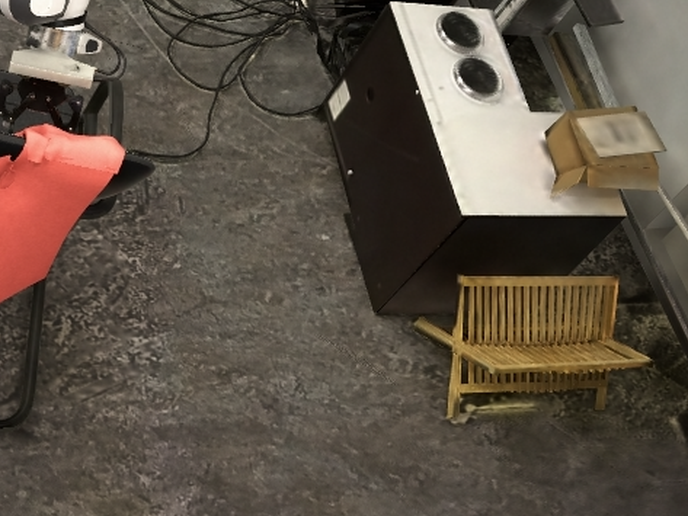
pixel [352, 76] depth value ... 4.03 meters
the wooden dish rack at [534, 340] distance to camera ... 3.93 meters
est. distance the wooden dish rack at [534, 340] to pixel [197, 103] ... 1.02 meters
